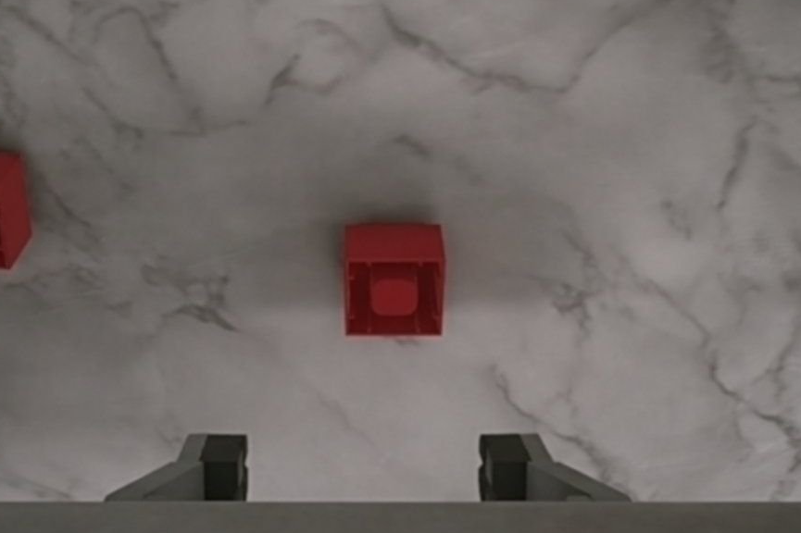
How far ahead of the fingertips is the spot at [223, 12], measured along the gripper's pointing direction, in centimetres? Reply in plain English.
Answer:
Measured along the approach axis, the fingertips are short of the spot at [223, 12] by 3.8 centimetres.
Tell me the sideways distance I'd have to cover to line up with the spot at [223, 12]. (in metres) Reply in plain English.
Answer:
The left-right offset of the spot at [223, 12] with respect to the end effector is 0.040 metres to the left.
